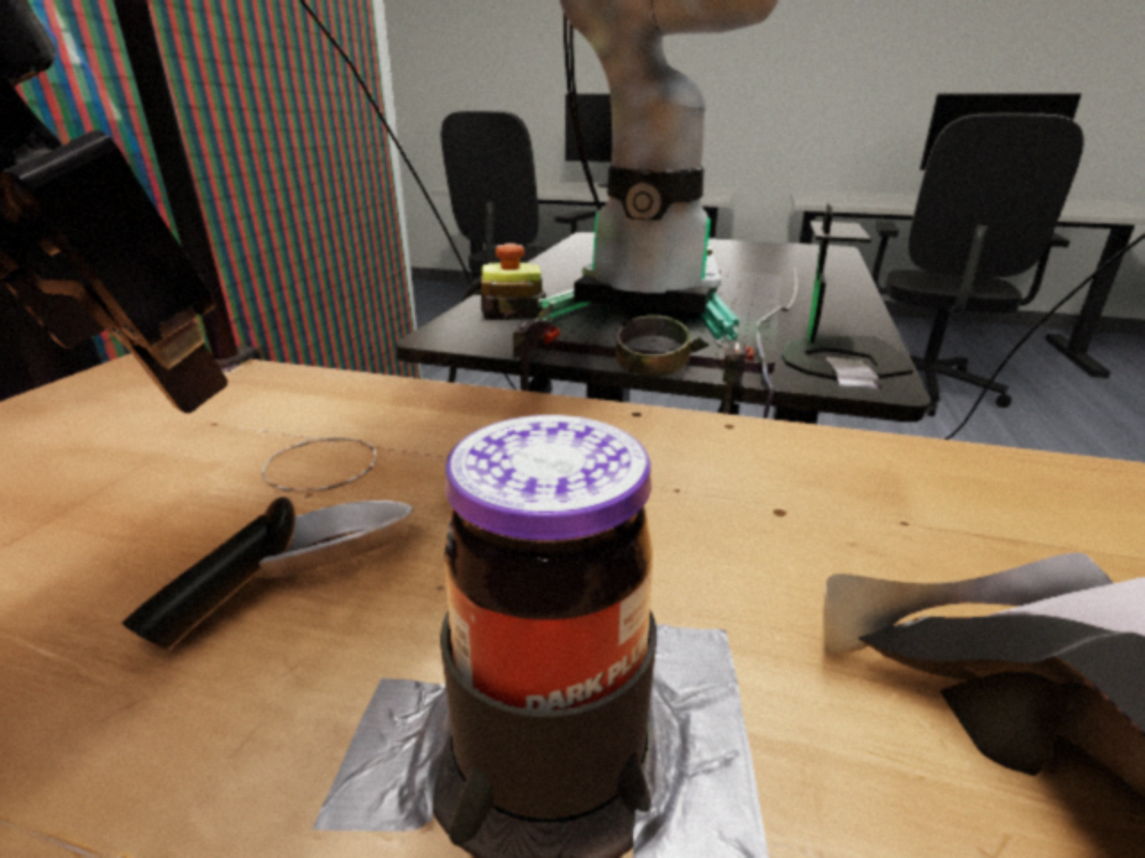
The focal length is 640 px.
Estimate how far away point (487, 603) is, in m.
0.193
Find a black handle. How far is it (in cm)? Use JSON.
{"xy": [161, 617], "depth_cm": 30.1}
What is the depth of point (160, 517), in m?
0.413
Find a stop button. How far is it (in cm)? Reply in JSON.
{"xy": [507, 288], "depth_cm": 85.3}
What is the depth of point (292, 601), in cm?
34.3
